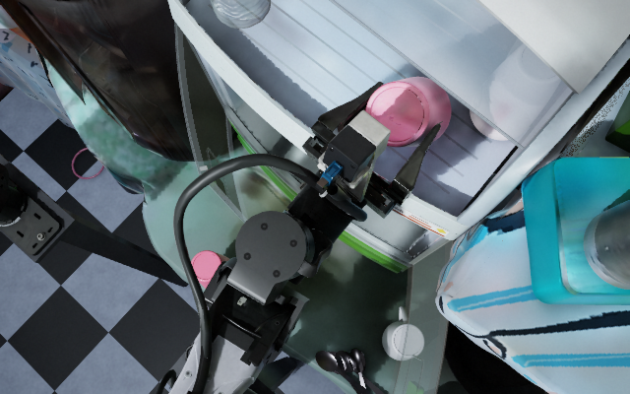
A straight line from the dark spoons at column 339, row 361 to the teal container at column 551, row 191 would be 76 centimetres long.
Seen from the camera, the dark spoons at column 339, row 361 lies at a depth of 108 centimetres.
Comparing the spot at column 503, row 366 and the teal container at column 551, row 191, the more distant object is the spot at column 503, row 366.
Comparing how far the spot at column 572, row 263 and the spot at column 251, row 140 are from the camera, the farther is the spot at column 251, row 140.
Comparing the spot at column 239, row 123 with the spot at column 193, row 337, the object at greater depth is the spot at column 193, row 337.
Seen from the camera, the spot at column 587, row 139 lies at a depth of 50 centimetres.
